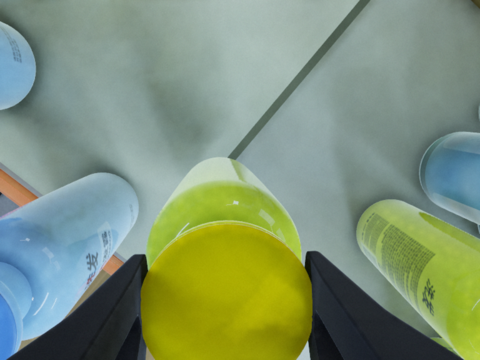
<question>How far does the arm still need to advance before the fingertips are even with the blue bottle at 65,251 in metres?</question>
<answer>0.058 m</answer>
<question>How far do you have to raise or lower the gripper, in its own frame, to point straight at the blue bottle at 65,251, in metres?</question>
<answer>Down: 0.040 m</answer>
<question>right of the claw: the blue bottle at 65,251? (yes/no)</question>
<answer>No</answer>
